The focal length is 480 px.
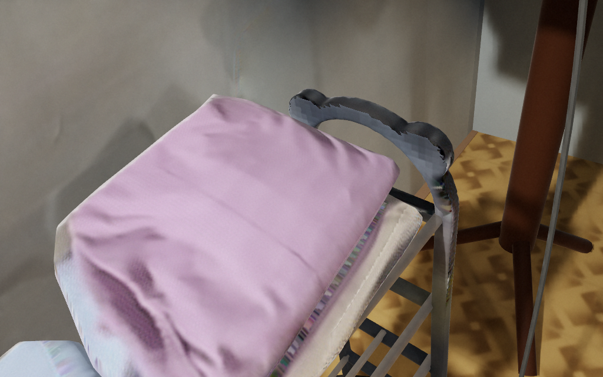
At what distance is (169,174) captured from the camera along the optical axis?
1.186 feet

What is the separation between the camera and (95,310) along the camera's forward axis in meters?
0.296

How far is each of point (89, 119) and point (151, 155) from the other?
6.85 inches

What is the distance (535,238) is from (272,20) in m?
0.671

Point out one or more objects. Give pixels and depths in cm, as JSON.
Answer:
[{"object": "grey iron cord", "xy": [555, 207], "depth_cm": 43.5}, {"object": "pink cloth", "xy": [195, 250], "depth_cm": 31.1}]

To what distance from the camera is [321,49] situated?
0.792 meters

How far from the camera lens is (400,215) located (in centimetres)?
39.5

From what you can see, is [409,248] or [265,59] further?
[265,59]

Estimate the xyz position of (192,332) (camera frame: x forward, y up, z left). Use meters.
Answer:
(0.274, -0.083, 0.063)

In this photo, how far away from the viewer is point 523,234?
0.931 metres

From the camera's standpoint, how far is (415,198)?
47.2cm

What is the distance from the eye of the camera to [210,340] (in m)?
0.270

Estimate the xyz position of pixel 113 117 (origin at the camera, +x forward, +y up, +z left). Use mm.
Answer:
(532, 79, 210)

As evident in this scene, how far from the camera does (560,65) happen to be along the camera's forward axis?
0.696 metres

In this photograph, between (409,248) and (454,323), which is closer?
(409,248)

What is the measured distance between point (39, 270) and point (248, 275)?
341mm

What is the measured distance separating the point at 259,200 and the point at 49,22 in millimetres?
290

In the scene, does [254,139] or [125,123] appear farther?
[125,123]
